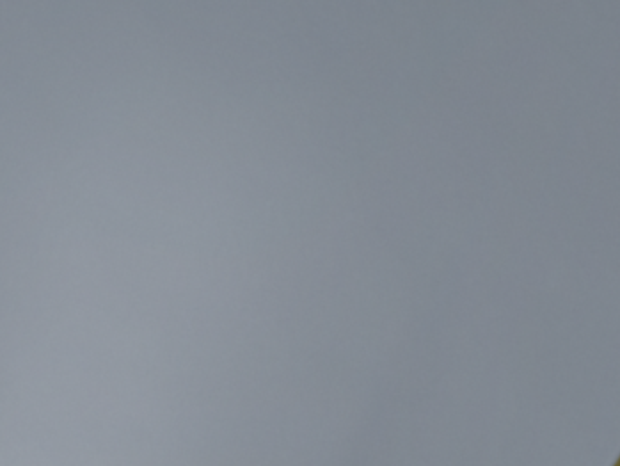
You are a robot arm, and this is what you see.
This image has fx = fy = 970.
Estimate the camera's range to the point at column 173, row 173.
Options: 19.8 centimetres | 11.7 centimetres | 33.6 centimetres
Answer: 19.8 centimetres
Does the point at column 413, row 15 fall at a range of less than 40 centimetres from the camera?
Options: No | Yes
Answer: Yes
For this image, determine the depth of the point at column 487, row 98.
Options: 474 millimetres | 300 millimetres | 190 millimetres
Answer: 190 millimetres
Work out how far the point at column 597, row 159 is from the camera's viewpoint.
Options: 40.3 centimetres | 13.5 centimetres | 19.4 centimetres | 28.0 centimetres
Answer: 19.4 centimetres
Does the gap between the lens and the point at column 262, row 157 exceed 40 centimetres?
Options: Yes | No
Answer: No
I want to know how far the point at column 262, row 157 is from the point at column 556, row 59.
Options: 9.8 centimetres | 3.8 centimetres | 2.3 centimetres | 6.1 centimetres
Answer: 6.1 centimetres
